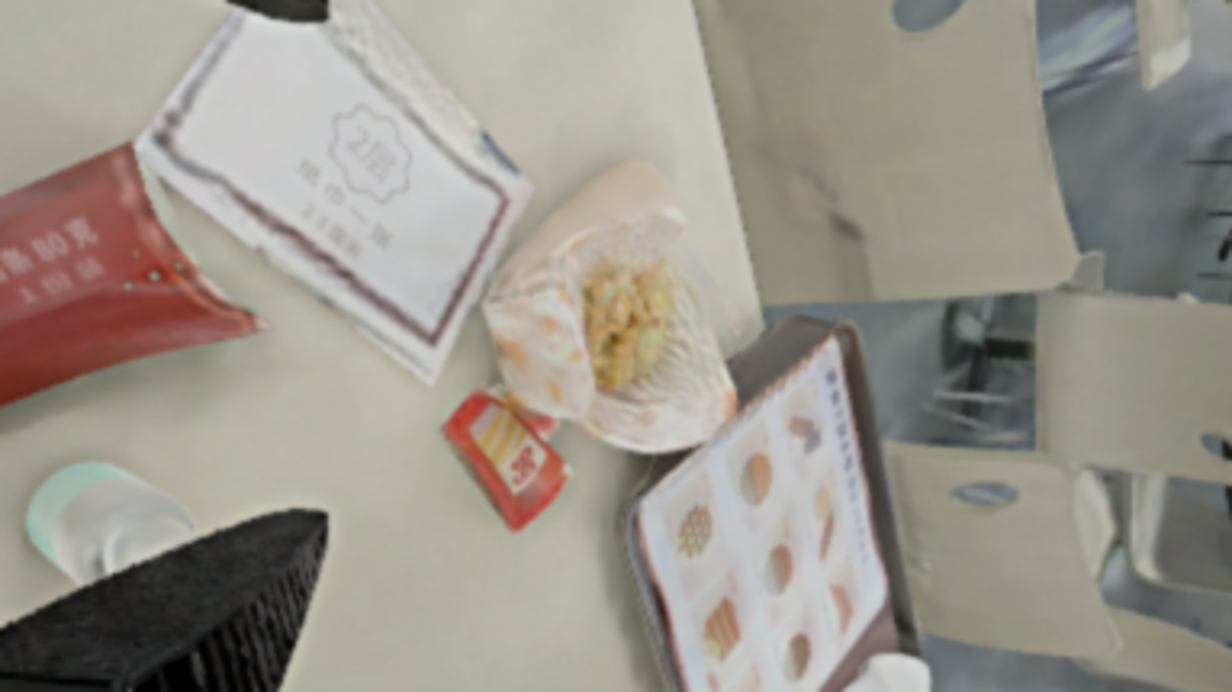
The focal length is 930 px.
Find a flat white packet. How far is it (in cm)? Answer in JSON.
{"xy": [413, 220], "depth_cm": 46.0}
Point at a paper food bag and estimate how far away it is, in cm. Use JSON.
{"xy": [606, 217], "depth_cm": 50.3}
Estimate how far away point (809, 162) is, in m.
0.902
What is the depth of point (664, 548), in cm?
61.3
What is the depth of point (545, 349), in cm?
46.5
